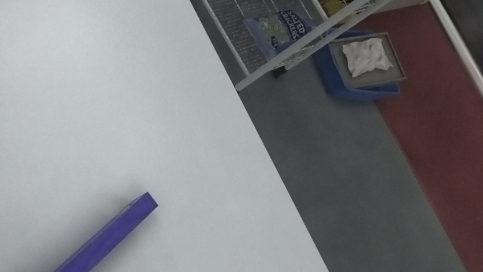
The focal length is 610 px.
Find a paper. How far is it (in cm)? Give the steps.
Pixel: (357, 61)
Opposite edges: (363, 40), (370, 70)
Apparent size = sqrt((370 - 363)**2 + (70 - 40)**2) = 31 px
True size ~ 10.3 cm
Depth = focal length * true size / apparent size = 610 * 10.3 / 31 = 202.7 cm
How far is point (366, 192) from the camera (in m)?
1.86
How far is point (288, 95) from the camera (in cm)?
182.3
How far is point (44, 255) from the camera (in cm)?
31.1
